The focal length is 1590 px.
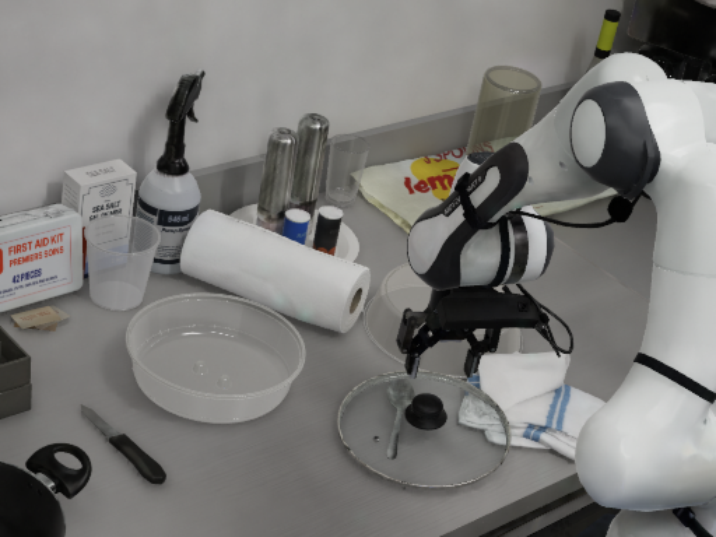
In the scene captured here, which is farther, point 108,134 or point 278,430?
point 108,134

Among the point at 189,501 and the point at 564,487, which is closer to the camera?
the point at 189,501

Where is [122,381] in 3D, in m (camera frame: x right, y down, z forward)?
(-0.334, 0.159, 2.247)

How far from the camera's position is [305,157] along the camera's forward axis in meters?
2.578

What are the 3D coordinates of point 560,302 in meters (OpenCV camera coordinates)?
(0.334, 0.057, 2.627)

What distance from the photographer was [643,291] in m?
2.704

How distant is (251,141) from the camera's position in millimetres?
2652

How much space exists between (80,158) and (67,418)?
0.461 meters

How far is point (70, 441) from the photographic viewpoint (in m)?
2.116

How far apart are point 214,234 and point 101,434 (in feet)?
1.408

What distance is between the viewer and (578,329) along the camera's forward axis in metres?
2.566

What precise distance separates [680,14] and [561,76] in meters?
0.257

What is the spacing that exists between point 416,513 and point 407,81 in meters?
0.982

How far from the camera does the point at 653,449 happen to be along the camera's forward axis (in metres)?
1.540

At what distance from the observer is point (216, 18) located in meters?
2.462

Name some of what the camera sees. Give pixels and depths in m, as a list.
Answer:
- steel grinder (278, 146): 2.491 m
- white paper towel roll (262, 280): 2.414 m
- glass lid (417, 449): 2.174 m
- small brown packets (30, 316): 2.324 m
- clear plastic bowl (252, 374): 2.308 m
- clear plastic cup (125, 274): 2.347 m

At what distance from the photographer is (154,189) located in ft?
7.973

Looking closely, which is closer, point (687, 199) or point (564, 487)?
point (687, 199)
